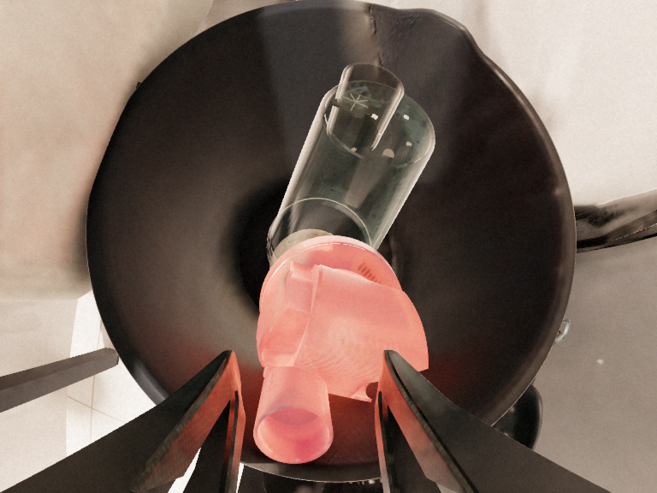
point-to-point distance the spot at pixel (313,50)–the spot at pixel (454,251) (mm)	191
lens-to-spot at pixel (313,50) distance (mm)	194
more distant: the spot at pixel (454,251) or the spot at pixel (126,470)	spot at pixel (454,251)
depth order the spot at pixel (145,126) vs the spot at pixel (551,413) - farther	spot at pixel (551,413)
d(the spot at pixel (150,229), the spot at pixel (551,413)) (mm)	463
